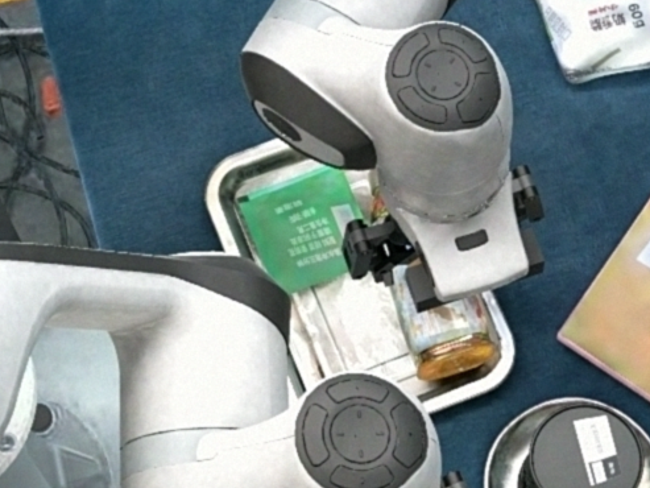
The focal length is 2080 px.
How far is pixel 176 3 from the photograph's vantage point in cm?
173.2

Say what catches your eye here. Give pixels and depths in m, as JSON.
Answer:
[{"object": "mesh holder", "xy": [587, 450], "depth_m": 1.496}]

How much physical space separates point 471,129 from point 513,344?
0.390 metres

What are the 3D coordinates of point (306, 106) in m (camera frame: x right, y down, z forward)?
(-0.011, -0.086, 1.293)

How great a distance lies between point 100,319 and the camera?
1124 millimetres

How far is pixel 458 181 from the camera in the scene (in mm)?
1298

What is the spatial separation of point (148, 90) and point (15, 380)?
724mm

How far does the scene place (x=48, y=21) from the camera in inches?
68.13

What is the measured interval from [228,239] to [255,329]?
482 mm

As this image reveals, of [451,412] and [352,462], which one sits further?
[451,412]

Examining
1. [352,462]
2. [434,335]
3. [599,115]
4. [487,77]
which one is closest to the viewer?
[352,462]

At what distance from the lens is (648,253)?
1634mm

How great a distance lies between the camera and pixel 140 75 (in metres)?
1.711

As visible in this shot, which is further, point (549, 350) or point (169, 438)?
point (549, 350)

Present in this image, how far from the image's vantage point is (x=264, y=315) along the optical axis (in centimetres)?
117.0

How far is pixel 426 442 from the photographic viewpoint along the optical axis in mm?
1110

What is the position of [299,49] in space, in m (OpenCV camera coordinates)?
(-0.016, -0.121, 1.291)

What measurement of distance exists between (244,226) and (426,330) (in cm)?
18.8
